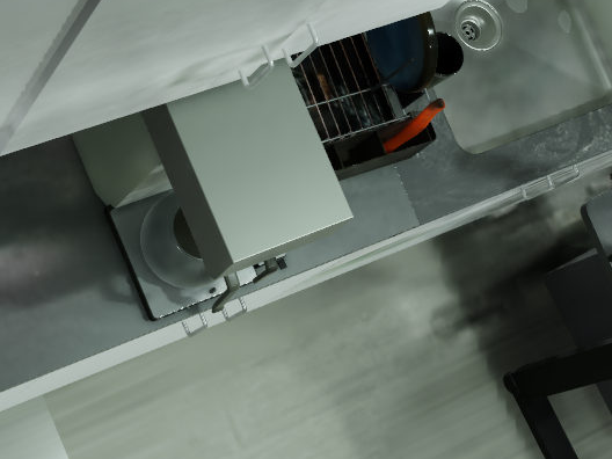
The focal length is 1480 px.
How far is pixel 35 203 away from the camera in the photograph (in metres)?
2.55

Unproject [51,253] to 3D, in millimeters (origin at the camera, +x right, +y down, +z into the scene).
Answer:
(-435, 41, 2542)

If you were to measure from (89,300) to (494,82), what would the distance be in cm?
106.6

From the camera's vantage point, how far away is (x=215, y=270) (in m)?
2.24

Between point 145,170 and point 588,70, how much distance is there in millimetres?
1247

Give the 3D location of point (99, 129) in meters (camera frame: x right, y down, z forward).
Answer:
(-0.344, -0.166, 2.474)

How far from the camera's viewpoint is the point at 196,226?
7.379ft

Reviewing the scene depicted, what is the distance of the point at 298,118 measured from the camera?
7.452 ft

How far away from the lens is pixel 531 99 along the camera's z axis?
124.66 inches

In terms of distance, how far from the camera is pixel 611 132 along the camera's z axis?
9.989 feet

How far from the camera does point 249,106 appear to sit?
2.25m

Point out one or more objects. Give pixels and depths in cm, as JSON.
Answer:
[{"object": "orange handled utensil", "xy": [414, 129], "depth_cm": 269.9}]

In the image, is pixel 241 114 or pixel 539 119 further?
pixel 539 119

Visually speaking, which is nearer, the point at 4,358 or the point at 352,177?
the point at 4,358

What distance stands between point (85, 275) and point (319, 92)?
584mm

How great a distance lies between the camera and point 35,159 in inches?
101.27

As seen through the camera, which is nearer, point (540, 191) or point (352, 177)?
point (352, 177)

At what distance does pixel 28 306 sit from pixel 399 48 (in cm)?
80.0
